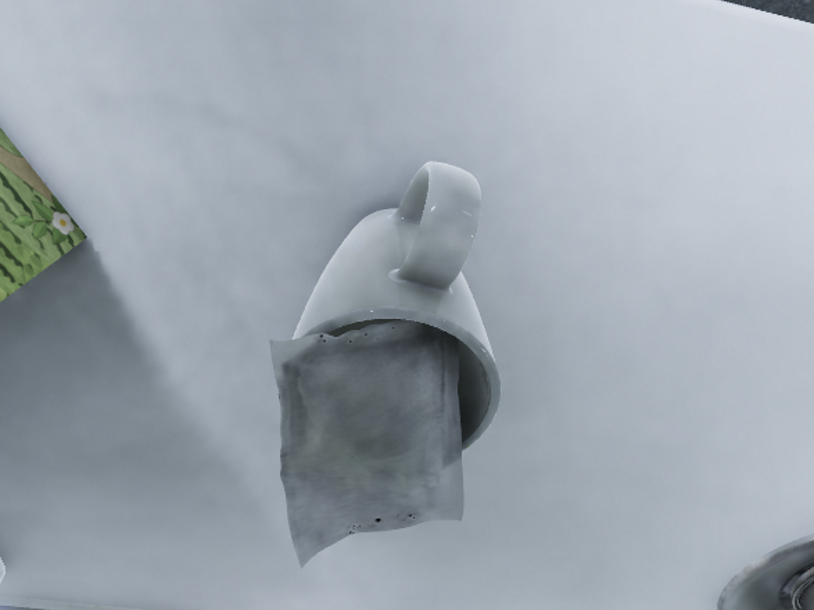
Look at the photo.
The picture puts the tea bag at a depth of 13.4 centimeters.
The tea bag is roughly 5.9 centimeters across.
